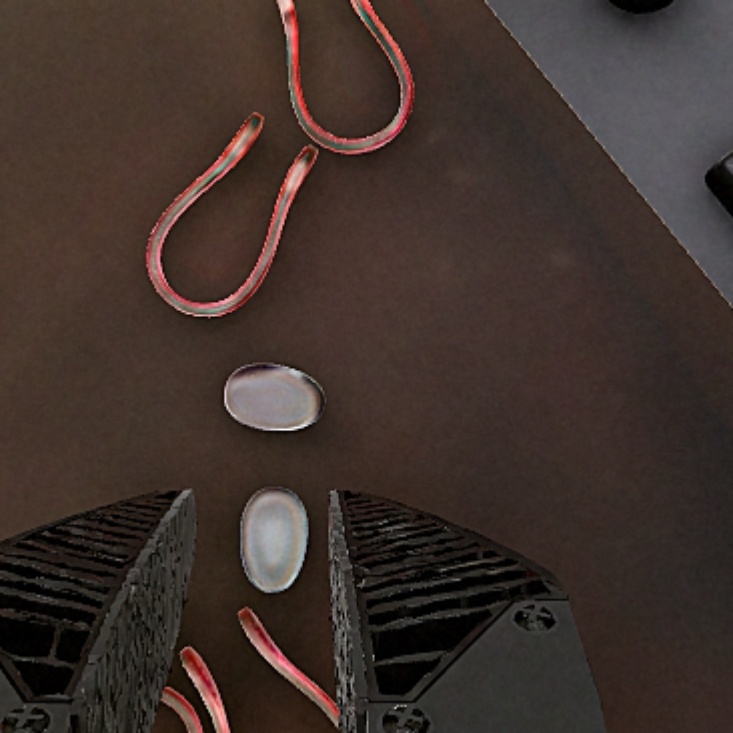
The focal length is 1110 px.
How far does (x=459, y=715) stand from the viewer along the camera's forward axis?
0.113 metres

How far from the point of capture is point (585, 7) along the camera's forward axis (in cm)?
63.2

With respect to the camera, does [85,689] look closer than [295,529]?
Yes

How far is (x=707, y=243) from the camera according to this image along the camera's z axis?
0.619 m

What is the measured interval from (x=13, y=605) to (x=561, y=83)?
55.1 centimetres

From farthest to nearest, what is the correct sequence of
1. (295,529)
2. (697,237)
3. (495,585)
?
(697,237)
(295,529)
(495,585)

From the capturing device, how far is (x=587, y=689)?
0.117 metres

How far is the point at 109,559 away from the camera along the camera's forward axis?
0.142 meters

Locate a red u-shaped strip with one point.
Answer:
(397, 59)

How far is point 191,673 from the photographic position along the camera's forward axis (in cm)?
19.0

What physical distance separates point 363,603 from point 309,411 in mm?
69

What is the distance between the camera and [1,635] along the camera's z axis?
13.0 centimetres

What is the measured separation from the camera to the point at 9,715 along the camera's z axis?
10.9 centimetres

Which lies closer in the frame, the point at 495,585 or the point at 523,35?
the point at 495,585

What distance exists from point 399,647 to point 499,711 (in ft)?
0.059

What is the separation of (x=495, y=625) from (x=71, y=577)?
2.04 inches

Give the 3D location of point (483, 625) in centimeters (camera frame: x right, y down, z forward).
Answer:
(1.3, 2.9, 12.8)

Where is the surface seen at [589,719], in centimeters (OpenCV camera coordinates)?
(2.2, 3.5, 11.2)
